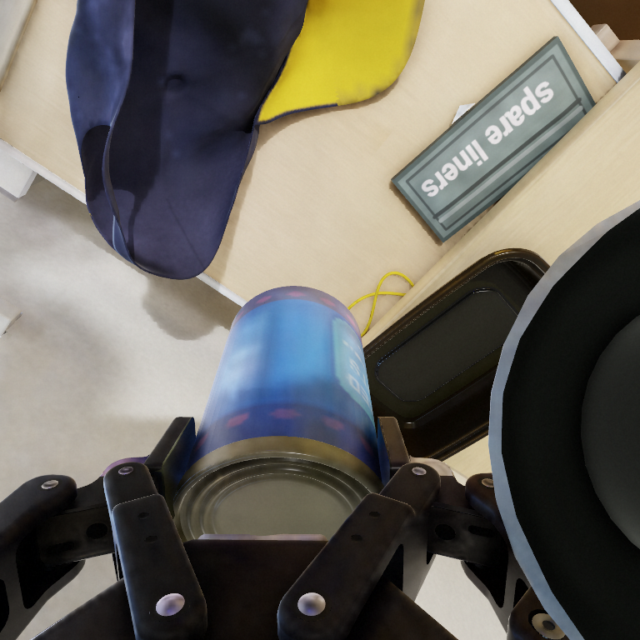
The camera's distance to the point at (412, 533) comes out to 10.9 cm.
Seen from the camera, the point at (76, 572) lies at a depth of 12.6 cm.
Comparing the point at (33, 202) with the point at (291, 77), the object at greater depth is the point at (33, 202).
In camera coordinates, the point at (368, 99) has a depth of 36.0 cm.
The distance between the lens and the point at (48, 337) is 39.9 cm.
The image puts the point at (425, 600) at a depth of 51.0 cm.
